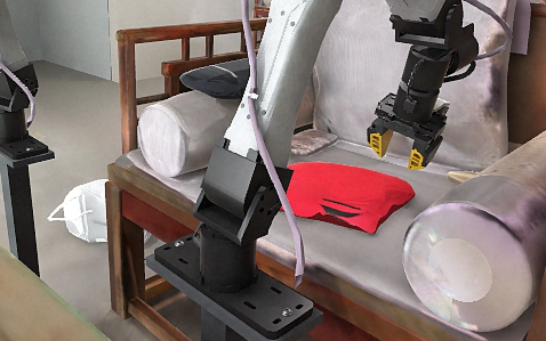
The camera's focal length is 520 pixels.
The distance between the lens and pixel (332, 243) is 31 in.
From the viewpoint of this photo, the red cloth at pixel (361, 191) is 36 in away.
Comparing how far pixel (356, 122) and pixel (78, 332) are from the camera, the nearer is pixel (78, 332).
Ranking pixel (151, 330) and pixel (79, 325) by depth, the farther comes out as pixel (151, 330).
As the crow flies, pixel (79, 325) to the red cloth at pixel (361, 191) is 22 in.
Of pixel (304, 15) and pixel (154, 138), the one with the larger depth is pixel (154, 138).
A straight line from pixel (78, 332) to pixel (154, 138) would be 22 in long.
